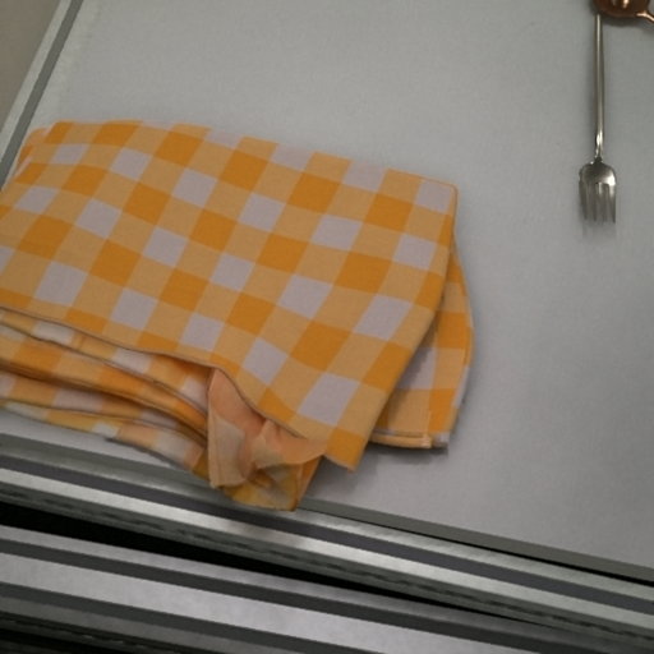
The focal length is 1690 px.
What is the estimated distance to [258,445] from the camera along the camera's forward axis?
3.494 feet

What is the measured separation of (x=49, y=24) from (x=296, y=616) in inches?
20.51

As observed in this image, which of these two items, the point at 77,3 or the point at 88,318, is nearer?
the point at 88,318

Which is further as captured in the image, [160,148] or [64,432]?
[160,148]

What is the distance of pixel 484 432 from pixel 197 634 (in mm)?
230

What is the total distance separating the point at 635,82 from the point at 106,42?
0.407 metres

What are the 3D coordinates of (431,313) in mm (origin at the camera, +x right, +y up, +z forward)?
(70, 9, 1127)

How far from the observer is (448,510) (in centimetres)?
108.9

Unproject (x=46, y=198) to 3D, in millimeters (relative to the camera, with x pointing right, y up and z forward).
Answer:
(-191, 87, 1150)

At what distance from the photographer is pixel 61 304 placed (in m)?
1.120

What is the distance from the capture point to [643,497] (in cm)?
110.0

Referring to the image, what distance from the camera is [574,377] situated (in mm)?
1148

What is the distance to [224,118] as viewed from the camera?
1.259 m

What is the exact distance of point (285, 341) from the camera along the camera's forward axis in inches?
44.17

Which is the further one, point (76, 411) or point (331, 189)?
point (331, 189)

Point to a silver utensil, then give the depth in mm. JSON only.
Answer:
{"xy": [597, 173], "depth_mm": 1243}

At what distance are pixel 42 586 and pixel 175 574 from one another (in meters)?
0.086

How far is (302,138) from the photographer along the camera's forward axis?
4.107 feet
